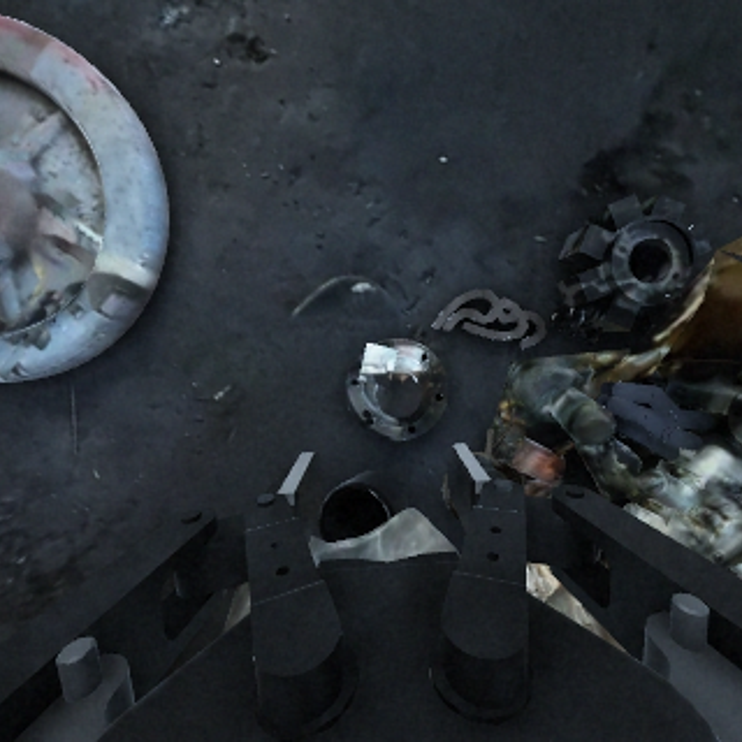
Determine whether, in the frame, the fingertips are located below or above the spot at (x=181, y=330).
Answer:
Below.
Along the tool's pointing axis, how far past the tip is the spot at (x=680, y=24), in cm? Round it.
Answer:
Approximately 12 cm.
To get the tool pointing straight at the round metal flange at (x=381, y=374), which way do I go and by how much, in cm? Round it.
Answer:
0 cm to the left and 3 cm up.
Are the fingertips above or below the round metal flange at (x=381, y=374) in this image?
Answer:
Below.
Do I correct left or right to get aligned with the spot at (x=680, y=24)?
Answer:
Right.
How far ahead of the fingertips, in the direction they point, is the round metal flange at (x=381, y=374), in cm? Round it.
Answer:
Approximately 7 cm.
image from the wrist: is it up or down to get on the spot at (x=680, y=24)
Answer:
Up.
